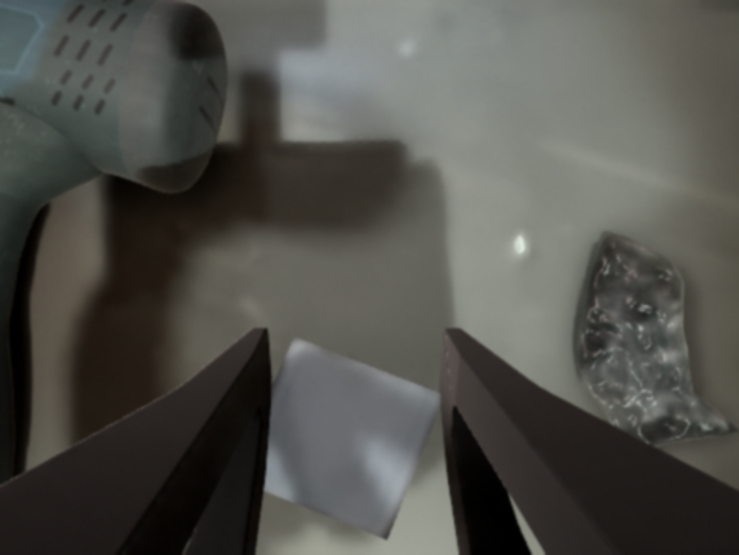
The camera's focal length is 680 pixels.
Taking 8 centimetres as the threshold, is the white paper square near (x=344, y=412) beyond it from the camera?
1) No 2) Yes
2)
Which one is deeper in the image, the spot at pixel (x=541, y=466) or the spot at pixel (x=590, y=381)?
1) the spot at pixel (x=541, y=466) 2) the spot at pixel (x=590, y=381)
2)
I want to know how far the spot at pixel (x=558, y=503) is from the camera.
1) 9 centimetres 2) 13 centimetres 3) 18 centimetres 4) 6 centimetres
4)
Depth of the spot at pixel (x=0, y=301) from the viewer?
1) 11 centimetres 2) 18 centimetres
2)
